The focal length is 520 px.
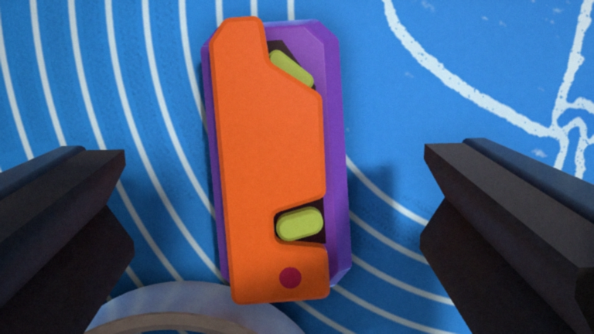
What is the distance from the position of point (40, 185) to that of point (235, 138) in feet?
0.154

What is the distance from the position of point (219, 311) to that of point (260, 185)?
3.4 cm

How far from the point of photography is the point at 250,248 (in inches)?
4.67

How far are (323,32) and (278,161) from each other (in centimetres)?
3.2

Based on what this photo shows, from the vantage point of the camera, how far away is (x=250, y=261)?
0.391 ft

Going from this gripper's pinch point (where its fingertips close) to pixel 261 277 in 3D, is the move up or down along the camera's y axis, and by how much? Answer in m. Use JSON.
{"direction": "down", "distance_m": 0.020}

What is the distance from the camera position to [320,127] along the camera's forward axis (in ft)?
0.381

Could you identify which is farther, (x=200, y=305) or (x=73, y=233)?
(x=200, y=305)

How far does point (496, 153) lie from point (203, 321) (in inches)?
3.01

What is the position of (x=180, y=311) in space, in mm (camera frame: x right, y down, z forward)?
(-27, 34, 123)

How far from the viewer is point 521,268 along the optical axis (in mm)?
66

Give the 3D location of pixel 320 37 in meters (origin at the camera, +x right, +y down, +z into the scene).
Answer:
(0.005, -0.030, 0.119)

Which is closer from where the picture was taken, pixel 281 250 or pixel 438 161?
pixel 438 161

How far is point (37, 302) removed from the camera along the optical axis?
0.227 feet

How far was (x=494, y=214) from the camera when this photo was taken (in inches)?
2.61

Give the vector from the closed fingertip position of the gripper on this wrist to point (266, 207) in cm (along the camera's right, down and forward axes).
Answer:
(-0.3, 0.4, 1.1)

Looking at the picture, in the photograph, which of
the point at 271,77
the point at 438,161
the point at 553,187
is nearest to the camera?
the point at 553,187

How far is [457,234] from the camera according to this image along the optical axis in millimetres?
90

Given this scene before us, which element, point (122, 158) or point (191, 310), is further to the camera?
point (191, 310)

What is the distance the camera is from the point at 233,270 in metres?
0.119

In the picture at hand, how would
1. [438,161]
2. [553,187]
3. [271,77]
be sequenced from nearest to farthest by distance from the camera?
[553,187] < [438,161] < [271,77]

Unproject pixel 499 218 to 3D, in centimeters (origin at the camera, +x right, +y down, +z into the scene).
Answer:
(2.5, 0.6, 6.5)

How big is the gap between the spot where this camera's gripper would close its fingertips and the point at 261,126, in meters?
0.017

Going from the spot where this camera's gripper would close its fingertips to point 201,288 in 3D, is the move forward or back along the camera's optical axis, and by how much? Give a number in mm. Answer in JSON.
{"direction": "forward", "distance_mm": 32}

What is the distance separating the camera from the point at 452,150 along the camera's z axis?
9.3 cm

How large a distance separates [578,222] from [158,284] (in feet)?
0.367

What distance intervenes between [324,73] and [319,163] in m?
0.021
